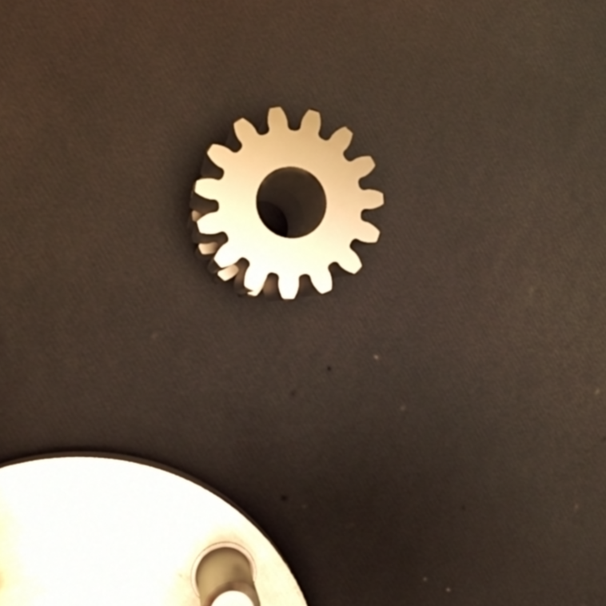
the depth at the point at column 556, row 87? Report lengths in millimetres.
222 millimeters
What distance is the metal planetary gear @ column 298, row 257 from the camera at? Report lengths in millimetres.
154 millimeters
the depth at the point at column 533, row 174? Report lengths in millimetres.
220 millimeters
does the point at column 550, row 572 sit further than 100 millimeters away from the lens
Yes
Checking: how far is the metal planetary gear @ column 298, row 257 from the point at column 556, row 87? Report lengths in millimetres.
119 millimeters
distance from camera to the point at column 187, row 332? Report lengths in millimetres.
200 millimeters
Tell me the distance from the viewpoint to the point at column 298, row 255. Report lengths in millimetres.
154 millimeters
